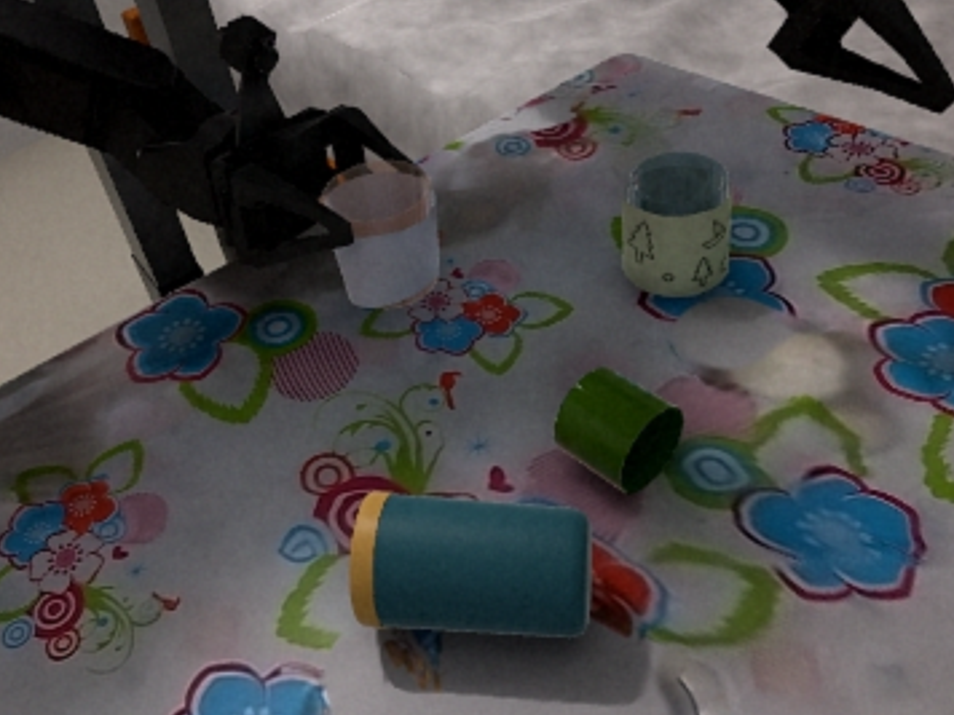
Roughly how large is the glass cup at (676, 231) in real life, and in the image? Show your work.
Physical size ≈ 9.2 cm
Endpoints: (676, 153), (676, 297)
Size in pixels = 297 - 153 = 144 px
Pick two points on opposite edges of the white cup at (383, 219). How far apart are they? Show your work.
Physical size ≈ 9.6 cm
Endpoints: (369, 162), (405, 305)
Size in pixels = √((405 - 369)² + (305 - 162)²) = 147 px
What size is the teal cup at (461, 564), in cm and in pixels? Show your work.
Physical size ≈ 10.7 cm
Endpoints: (351, 559), (592, 570)
Size in pixels = √((592 - 351)² + (570 - 559)²) = 241 px
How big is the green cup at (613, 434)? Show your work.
Physical size ≈ 4.9 cm
Endpoints: (591, 468), (644, 388)
Size in pixels = √((644 - 591)² + (468 - 388)²) = 96 px
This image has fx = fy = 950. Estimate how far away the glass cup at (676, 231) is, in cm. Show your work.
Distance from the camera = focal length × physical size / size in pixels = 950 × 9.2 / 144 = 60.7 cm
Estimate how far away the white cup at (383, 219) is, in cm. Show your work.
Distance from the camera = focal length × physical size / size in pixels = 950 × 9.6 / 147 = 62.0 cm
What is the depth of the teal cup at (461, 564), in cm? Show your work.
Distance from the camera = focal length × physical size / size in pixels = 950 × 10.7 / 241 = 42.2 cm
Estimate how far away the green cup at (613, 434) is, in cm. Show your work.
Distance from the camera = focal length × physical size / size in pixels = 950 × 4.9 / 96 = 48.5 cm
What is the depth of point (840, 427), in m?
0.512
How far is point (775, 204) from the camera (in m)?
0.662
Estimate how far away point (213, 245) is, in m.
2.039
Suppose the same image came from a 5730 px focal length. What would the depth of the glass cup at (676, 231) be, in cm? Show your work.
Distance from the camera = focal length × physical size / size in pixels = 5730 × 9.2 / 144 = 366.1 cm
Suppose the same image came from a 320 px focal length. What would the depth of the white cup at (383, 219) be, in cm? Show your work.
Distance from the camera = focal length × physical size / size in pixels = 320 × 9.6 / 147 = 20.9 cm
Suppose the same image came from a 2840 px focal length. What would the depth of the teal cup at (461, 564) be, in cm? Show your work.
Distance from the camera = focal length × physical size / size in pixels = 2840 × 10.7 / 241 = 126.1 cm
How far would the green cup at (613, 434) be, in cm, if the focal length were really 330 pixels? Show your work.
Distance from the camera = focal length × physical size / size in pixels = 330 × 4.9 / 96 = 16.8 cm
